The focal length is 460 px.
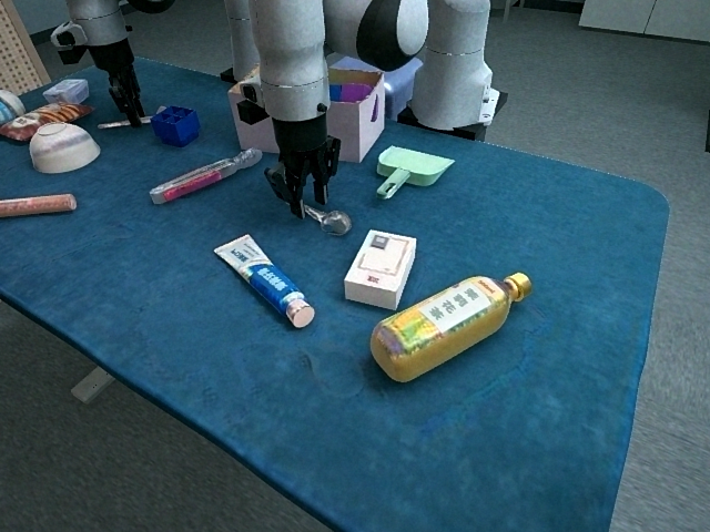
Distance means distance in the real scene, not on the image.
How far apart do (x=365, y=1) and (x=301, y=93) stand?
127 mm

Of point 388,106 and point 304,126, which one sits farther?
point 388,106

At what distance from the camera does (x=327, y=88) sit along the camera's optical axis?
1.983 ft

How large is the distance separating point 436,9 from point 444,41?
53 millimetres

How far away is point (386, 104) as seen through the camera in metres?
1.08

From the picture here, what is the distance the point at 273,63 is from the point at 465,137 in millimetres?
482

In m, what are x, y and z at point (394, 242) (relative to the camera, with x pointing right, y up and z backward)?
(0.055, 0.033, -0.647)

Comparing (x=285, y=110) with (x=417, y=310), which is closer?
(x=417, y=310)

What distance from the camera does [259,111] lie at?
2.134 ft

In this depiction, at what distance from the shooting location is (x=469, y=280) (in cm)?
55.3

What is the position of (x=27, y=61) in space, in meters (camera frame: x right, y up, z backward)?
(-1.085, 0.677, -1.532)

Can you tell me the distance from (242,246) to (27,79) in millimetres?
1390

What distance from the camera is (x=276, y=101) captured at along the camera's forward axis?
0.58m

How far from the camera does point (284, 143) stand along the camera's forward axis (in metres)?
0.63

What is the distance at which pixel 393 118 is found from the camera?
111.1 centimetres

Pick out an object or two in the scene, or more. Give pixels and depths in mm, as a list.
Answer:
- silver spoon (344, 222): 729 mm
- yellow tea bottle (448, 328): 503 mm
- light green dustpan (424, 169): 843 mm
- translucent plastic container (61, 91): 1063 mm

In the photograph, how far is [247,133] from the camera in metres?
0.89

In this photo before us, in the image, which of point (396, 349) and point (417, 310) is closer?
point (396, 349)
